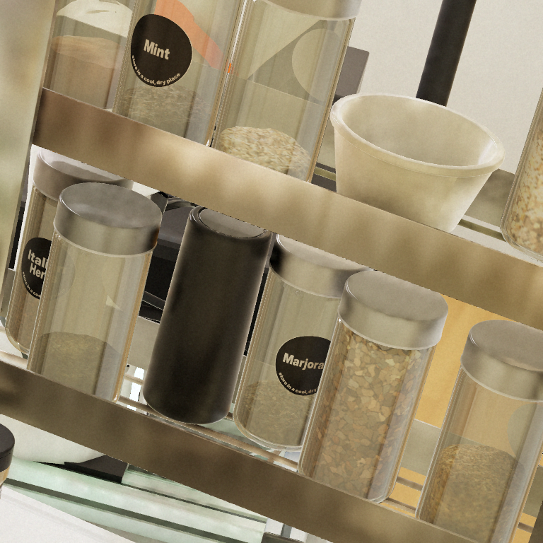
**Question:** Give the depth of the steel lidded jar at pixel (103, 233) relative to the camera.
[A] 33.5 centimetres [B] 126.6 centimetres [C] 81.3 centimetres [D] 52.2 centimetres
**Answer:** C

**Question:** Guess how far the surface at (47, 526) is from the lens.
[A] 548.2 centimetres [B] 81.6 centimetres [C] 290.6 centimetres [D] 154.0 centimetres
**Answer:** D

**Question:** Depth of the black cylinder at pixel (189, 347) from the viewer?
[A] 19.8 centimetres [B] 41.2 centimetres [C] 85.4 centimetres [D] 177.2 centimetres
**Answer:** C

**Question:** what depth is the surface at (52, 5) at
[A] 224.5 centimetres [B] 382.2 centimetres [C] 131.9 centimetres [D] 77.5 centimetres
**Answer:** D

